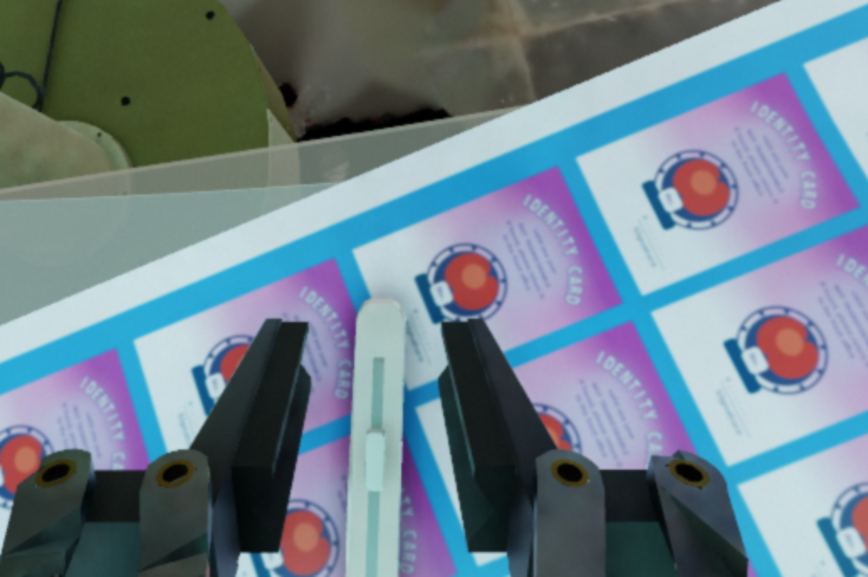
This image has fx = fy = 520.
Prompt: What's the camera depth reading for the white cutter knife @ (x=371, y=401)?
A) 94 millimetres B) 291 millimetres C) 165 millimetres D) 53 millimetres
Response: C) 165 millimetres

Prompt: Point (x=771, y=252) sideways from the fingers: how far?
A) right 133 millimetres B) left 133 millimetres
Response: A) right 133 millimetres

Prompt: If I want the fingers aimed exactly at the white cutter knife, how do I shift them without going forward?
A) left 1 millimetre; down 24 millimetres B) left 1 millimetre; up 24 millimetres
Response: A) left 1 millimetre; down 24 millimetres

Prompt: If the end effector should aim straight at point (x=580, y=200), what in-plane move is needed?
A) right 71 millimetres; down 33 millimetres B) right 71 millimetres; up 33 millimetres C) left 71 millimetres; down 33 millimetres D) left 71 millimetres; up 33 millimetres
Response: B) right 71 millimetres; up 33 millimetres

